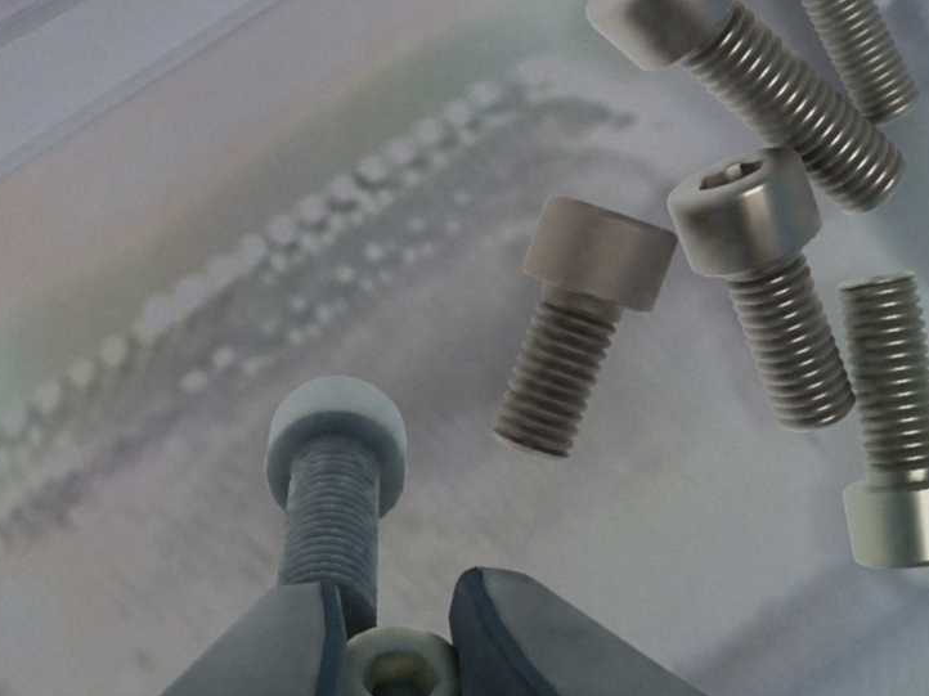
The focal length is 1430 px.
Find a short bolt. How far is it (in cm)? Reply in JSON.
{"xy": [741, 218], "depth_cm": 13.2}
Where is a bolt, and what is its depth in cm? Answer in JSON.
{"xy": [611, 272], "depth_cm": 13.0}
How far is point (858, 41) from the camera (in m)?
0.140
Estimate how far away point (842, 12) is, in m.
0.139
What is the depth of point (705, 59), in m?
0.134
